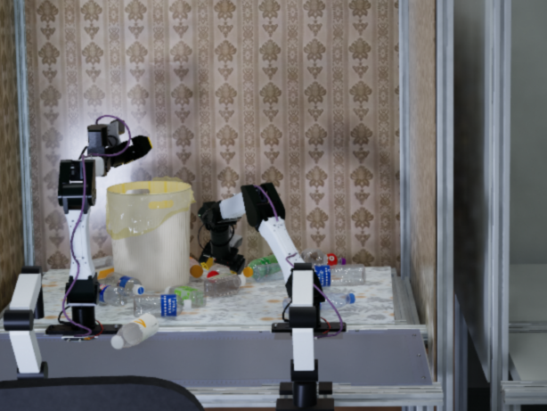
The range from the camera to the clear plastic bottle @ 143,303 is 3.95 m.
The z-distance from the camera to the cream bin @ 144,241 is 4.26 m.
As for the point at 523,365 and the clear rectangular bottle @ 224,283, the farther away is the clear rectangular bottle @ 224,283.
